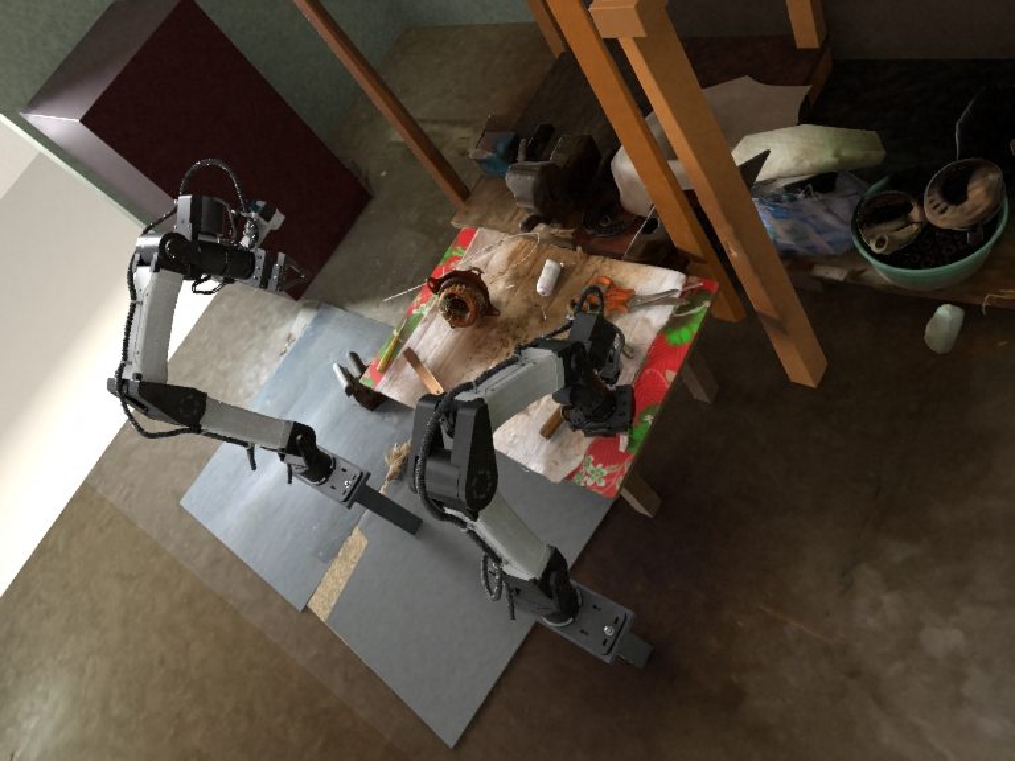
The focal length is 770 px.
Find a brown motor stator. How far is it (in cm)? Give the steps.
Position in the image: (463, 291)
Endpoints: (452, 270), (473, 323)
Apparent size = √((473 - 452)² + (323 - 270)²) = 57 px
Physical size ≈ 11.1 cm
Distance = focal length × physical size / apparent size = 770 × 11.1 / 57 = 149.9 cm
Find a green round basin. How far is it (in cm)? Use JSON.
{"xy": [931, 278], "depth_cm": 127.3}
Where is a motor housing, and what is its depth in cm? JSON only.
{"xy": [983, 180], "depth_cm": 121.3}
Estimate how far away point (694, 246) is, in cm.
147.7
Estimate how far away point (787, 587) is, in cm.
135.7
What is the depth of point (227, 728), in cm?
178.5
